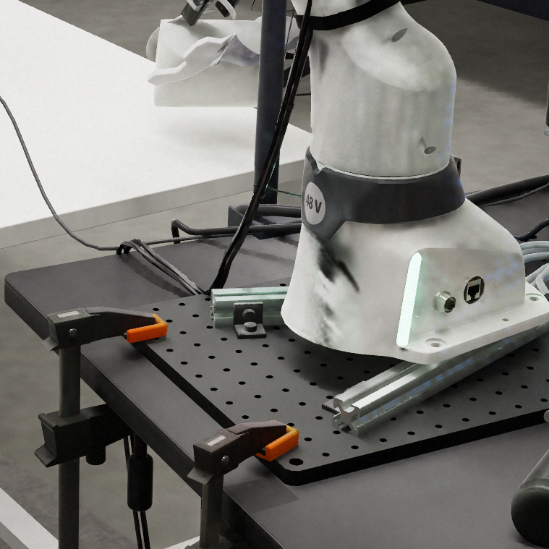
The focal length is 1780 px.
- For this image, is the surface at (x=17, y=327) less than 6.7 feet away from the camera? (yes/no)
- no
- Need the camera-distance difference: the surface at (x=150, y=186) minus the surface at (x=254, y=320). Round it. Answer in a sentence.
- The range offset of the surface at (x=150, y=186) beyond the surface at (x=254, y=320) is 2 feet.
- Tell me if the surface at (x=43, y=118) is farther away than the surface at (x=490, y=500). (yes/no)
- yes
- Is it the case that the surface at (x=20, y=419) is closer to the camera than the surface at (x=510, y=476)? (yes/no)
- no
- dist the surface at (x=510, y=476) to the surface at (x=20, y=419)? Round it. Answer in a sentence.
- From the surface at (x=510, y=476) to the surface at (x=20, y=419) it is 6 feet.
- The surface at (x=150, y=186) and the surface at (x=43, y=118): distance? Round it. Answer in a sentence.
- The distance of the surface at (x=150, y=186) from the surface at (x=43, y=118) is about 1 foot.
